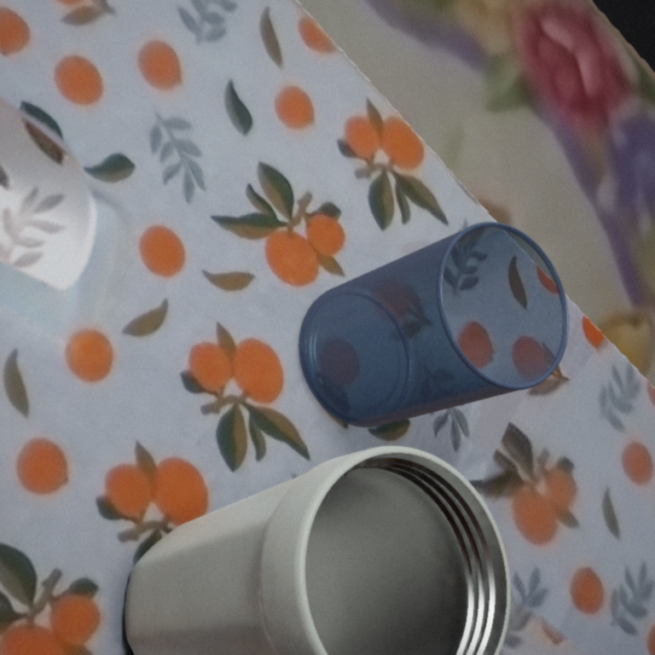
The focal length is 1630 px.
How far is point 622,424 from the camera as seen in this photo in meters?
0.797

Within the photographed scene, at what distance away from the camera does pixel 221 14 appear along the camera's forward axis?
2.321ft

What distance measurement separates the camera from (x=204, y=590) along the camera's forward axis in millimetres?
559

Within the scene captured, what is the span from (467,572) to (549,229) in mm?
630

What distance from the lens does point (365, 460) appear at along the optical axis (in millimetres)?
529

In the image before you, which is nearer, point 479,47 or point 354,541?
point 354,541

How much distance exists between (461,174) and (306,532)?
0.651m

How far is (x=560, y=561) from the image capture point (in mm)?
753

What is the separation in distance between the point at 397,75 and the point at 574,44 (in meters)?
0.183

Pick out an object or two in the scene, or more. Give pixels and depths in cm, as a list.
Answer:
- blue plastic cup (477,331): 69.3 cm

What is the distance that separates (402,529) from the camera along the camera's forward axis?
581mm

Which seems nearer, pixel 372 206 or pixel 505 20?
pixel 372 206

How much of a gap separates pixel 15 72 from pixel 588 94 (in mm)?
666

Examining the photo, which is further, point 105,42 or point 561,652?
point 561,652

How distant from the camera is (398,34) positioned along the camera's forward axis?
112.1 cm

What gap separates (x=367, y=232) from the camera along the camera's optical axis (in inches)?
28.68

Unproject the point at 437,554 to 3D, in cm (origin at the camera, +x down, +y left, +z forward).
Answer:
(8.0, -3.9, 57.4)

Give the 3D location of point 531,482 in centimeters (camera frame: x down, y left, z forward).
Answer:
(7.2, -9.4, 75.3)
